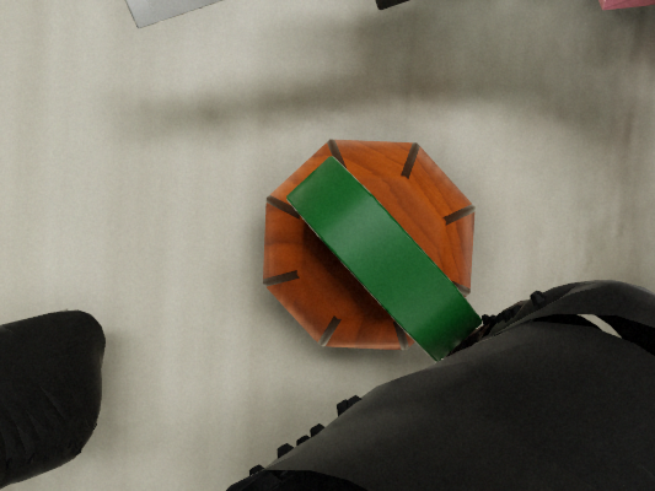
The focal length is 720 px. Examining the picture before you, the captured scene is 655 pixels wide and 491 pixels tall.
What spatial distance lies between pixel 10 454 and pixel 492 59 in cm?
9.5

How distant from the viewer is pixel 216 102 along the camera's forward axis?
12.4cm

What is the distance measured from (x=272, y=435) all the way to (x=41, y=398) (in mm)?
50

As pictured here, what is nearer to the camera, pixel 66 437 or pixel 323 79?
pixel 66 437

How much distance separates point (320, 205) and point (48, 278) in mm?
70

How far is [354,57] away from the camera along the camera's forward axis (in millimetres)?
124

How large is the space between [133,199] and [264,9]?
0.04 meters

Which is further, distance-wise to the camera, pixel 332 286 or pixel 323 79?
pixel 323 79

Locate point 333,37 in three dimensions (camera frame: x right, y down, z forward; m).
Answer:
(0.001, -0.036, 0.123)

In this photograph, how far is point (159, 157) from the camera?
12.4cm

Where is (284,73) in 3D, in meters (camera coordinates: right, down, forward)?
(-0.007, -0.030, 0.124)

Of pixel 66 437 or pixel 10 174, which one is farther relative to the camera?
pixel 10 174

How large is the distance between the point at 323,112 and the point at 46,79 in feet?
0.16

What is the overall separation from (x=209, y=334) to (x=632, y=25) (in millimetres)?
90

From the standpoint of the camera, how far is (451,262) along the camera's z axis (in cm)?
10.1

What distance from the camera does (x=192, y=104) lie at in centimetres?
12.4

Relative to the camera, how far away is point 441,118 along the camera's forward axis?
125 mm

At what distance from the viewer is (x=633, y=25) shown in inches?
4.89

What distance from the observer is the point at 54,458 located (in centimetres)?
8.9

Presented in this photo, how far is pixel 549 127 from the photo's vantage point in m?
0.12

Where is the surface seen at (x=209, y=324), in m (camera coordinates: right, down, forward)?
(-0.021, 0.014, 0.126)
